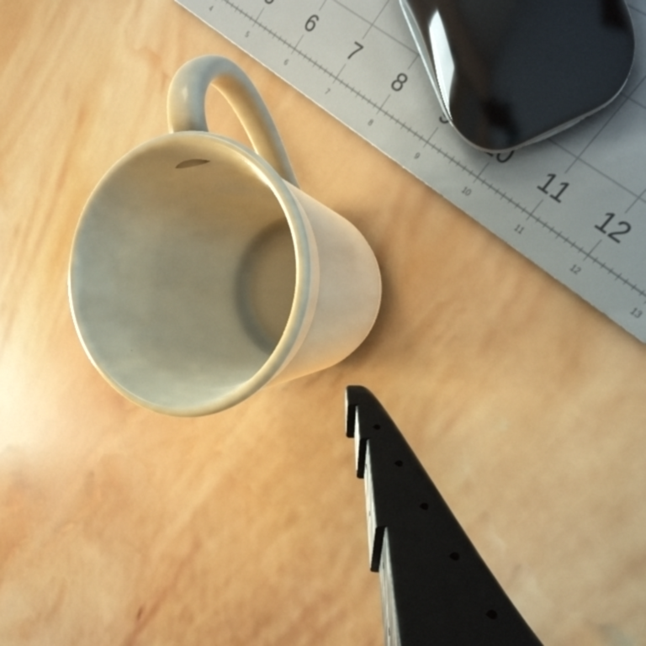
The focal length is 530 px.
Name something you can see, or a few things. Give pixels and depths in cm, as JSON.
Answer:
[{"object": "mug", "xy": [248, 308], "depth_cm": 24.0}]

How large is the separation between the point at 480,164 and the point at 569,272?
5.4 centimetres

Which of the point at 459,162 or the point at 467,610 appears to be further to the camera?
the point at 459,162

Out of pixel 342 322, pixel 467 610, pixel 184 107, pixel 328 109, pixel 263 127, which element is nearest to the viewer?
pixel 467 610

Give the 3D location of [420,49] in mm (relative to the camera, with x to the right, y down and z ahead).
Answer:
(39, -108, 209)

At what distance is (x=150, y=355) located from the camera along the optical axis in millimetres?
172

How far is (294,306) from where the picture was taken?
0.133 meters

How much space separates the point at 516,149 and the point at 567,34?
4.1 cm

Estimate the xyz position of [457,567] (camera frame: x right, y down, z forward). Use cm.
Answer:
(2.1, 3.9, 8.4)

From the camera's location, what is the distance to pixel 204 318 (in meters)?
0.213

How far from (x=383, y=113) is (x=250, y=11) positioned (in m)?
0.084

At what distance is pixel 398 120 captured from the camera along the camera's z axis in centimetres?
21.9

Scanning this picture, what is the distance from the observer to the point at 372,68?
0.731 feet

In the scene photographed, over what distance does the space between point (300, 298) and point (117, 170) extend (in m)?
0.069

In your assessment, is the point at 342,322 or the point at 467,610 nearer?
the point at 467,610

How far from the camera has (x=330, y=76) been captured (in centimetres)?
23.0

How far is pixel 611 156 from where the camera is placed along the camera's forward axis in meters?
0.191

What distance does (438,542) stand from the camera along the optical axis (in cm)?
8.8
